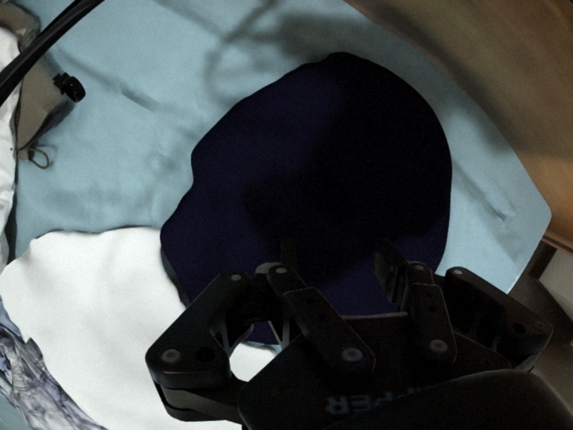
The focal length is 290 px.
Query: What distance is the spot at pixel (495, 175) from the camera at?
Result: About 264mm
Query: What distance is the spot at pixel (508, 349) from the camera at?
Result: About 72mm
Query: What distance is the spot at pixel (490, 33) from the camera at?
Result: About 136mm
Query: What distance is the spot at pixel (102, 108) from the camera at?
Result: About 239mm
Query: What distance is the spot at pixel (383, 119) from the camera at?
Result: About 185mm
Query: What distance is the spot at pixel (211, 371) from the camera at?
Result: About 67mm
